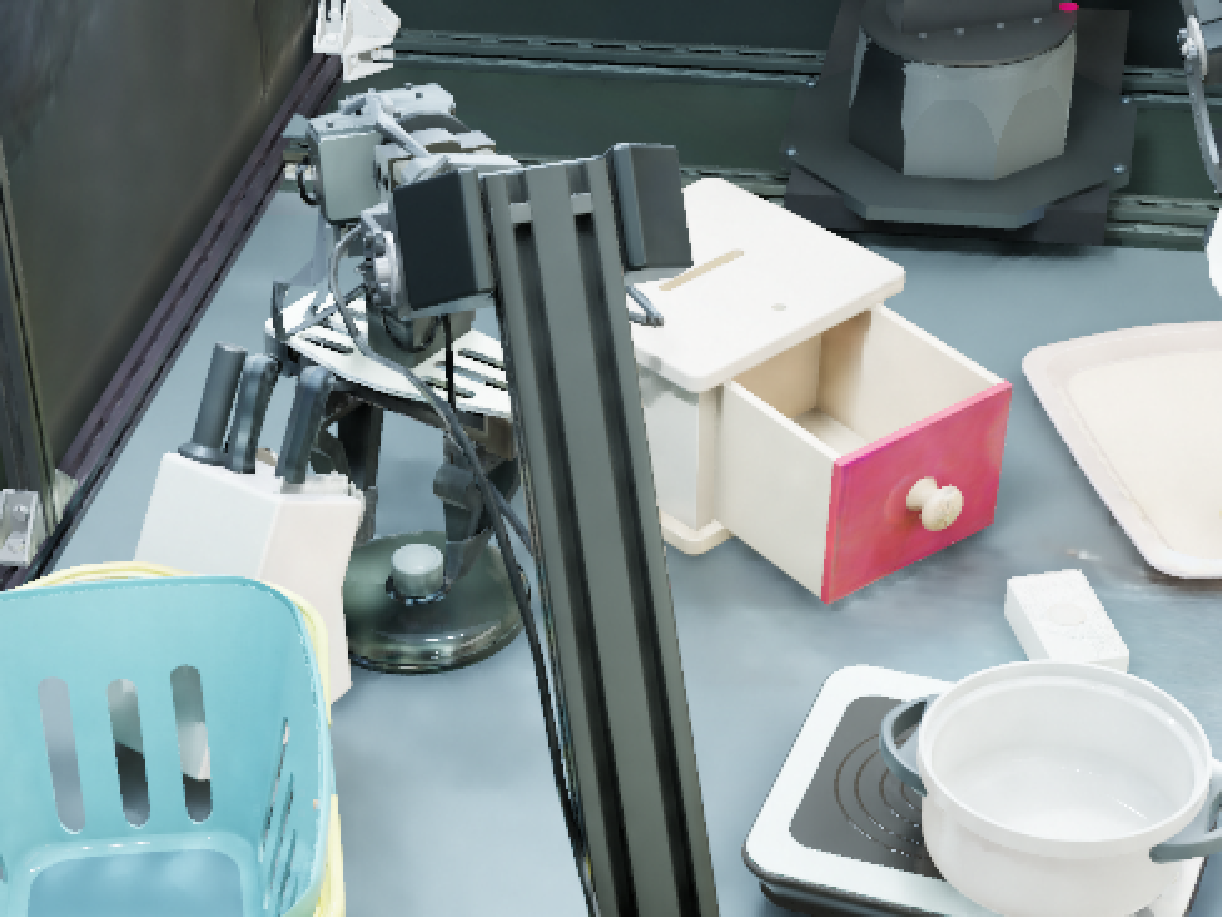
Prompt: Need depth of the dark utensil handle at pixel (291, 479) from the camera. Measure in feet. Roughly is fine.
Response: 4 ft

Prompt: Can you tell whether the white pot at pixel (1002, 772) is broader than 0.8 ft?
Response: No

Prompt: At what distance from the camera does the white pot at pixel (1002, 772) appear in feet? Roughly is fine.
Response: 4 ft

